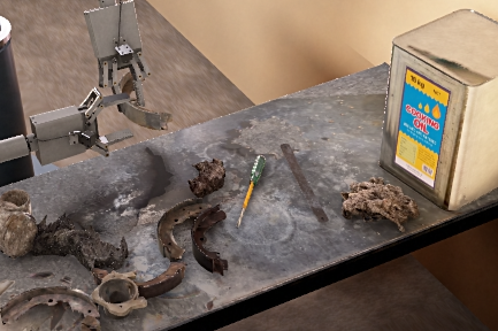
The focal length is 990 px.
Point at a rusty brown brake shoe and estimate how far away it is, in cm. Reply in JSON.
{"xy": [204, 221], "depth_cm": 220.8}
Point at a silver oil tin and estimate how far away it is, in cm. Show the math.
Position in the image: (457, 117)
Opposite edges: (433, 204), (478, 11)
Size in the image = √((478 − 433)² + (204 − 11)²) = 198 px
Real size ≈ 44.0 cm
Depth = focal length × real size ÷ size in the image = 990 × 44.0 ÷ 198 = 220.0 cm
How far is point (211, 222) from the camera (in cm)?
220.4
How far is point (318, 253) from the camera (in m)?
2.143
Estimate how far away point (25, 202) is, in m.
2.207
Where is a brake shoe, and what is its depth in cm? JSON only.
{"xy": [29, 301], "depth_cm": 203.9}
